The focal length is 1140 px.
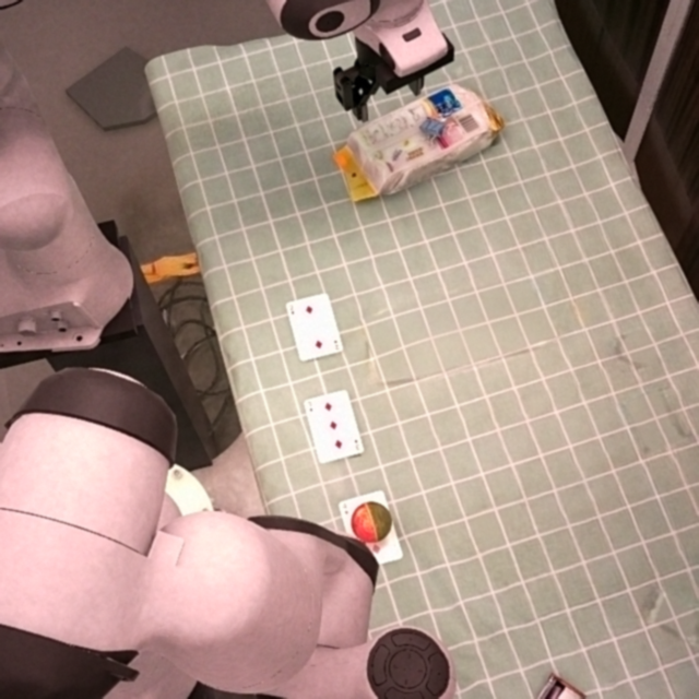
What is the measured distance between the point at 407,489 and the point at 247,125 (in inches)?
22.99

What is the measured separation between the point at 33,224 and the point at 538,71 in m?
0.814

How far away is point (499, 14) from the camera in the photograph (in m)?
1.686

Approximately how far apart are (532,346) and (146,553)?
85.3 centimetres

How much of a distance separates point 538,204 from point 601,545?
1.552 feet

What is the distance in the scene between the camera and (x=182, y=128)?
5.354 feet

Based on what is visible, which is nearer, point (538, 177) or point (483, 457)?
point (483, 457)

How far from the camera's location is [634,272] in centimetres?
150.2

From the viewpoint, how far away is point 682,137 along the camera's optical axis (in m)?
1.803

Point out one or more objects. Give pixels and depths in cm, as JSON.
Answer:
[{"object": "dark grey slab", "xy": [113, 90], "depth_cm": 257.7}, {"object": "playing card", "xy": [329, 435], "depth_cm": 143.0}]

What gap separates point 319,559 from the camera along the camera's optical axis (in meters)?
0.881

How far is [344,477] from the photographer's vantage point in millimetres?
1410

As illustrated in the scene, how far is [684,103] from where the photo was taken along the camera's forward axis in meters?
1.778

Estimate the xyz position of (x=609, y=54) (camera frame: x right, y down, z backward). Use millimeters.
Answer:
(452, -513, -1982)

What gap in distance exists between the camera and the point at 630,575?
1344 mm

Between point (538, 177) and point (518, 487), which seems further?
point (538, 177)

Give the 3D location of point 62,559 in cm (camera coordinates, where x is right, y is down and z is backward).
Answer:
(-16.5, 12.1, -65.8)

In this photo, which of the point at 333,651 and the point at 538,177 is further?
the point at 538,177
